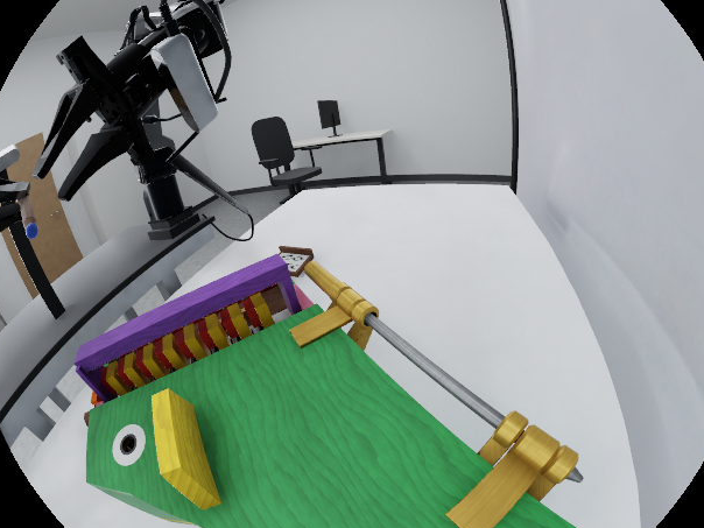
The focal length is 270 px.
Query: Let me know the depth of the rail seen at [171, 312]. [meters] Roughly is fine. Leave out the unit.
Result: 0.13
Query: At what distance from the camera does the spot at [206, 290] appear (meters)? Roughly is fine. Leave out the unit.
Result: 0.15
Query: Can you tell how much farther the camera is from the spot at [180, 364] than from the spot at [257, 378] (meters)? Roughly is fine. Leave out the unit.
Result: 0.02
Query: Tell me the distance from the viewpoint to the pin seen at [483, 408]. [meters] Roughly is fine. Leave out the unit.
Result: 0.09
